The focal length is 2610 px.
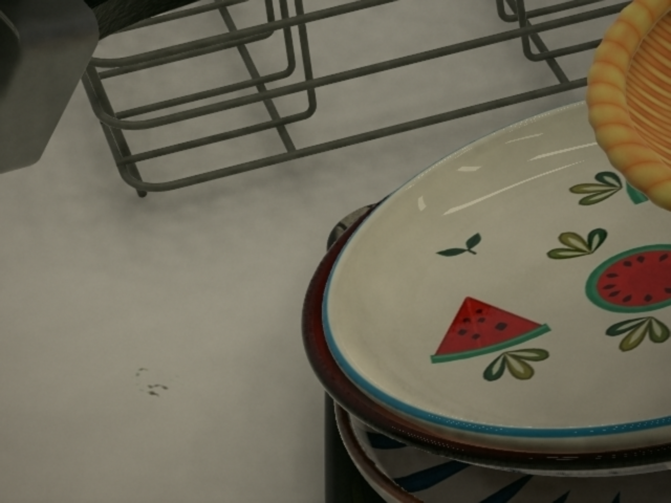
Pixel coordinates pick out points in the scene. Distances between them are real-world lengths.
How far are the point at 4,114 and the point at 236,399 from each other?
38.3 cm

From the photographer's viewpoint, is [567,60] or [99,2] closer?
[99,2]

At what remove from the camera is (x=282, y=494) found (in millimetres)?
841

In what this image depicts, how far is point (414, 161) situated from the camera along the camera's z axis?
980 mm

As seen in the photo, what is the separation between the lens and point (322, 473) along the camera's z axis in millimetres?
847

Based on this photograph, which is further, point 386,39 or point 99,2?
point 386,39

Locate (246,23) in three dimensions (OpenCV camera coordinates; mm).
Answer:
(-36, -94, 1071)

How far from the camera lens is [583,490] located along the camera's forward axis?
78.0cm

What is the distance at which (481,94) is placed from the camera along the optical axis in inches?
39.81

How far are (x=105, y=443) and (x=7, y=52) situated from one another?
0.387m

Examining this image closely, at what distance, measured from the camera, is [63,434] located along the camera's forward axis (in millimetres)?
876

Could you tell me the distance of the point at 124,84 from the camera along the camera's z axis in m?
1.044

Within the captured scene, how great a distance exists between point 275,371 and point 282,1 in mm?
164

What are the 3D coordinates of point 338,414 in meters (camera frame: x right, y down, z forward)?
(0.001, 0.051, 0.812)

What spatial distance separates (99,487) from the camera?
853 millimetres

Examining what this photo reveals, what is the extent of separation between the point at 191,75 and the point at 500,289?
25.3cm

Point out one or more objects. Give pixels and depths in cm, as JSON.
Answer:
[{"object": "wire dish rack", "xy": [130, 176], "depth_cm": 95.6}]

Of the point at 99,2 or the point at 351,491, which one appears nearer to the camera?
the point at 99,2
